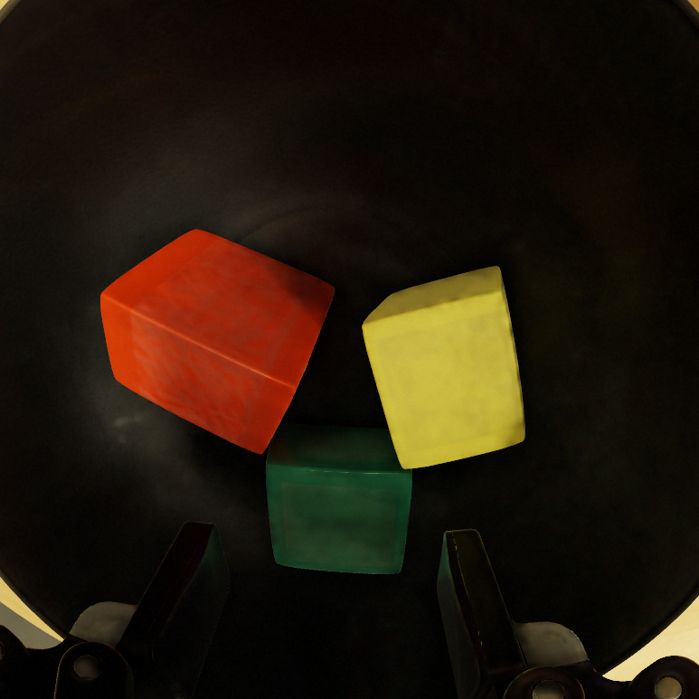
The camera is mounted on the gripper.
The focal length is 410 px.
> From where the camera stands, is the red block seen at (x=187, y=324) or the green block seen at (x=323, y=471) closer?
the red block
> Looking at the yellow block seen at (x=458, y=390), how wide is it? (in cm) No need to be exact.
3 centimetres
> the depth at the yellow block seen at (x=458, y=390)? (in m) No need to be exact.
0.08 metres
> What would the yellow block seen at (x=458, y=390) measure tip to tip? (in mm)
39 millimetres
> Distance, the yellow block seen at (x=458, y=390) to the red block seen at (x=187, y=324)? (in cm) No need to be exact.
5 centimetres
